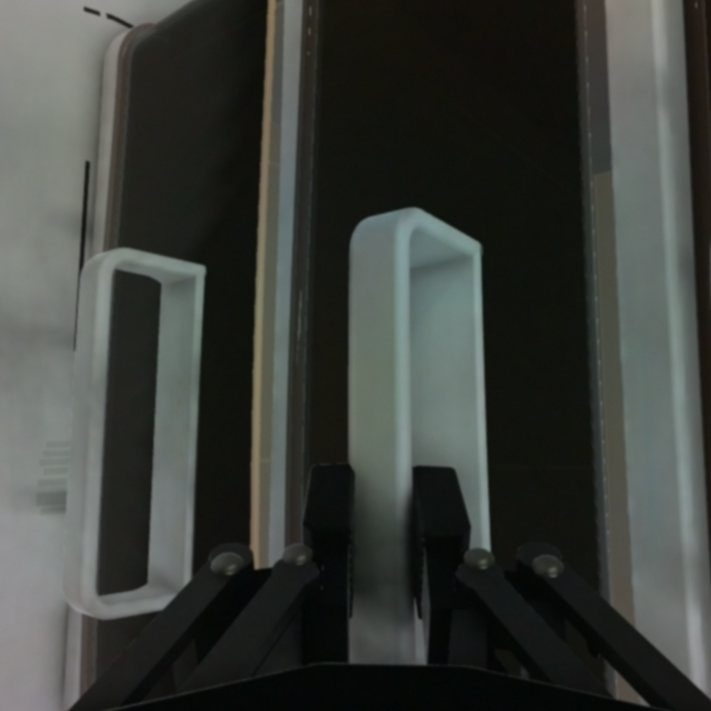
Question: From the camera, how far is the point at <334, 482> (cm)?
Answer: Around 13 centimetres

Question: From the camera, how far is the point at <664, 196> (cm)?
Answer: Around 14 centimetres

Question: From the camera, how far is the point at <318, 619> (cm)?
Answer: Around 10 centimetres

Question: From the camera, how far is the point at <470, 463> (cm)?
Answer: Around 15 centimetres

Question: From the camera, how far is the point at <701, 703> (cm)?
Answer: Around 8 centimetres

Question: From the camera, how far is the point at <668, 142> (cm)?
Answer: Around 14 centimetres

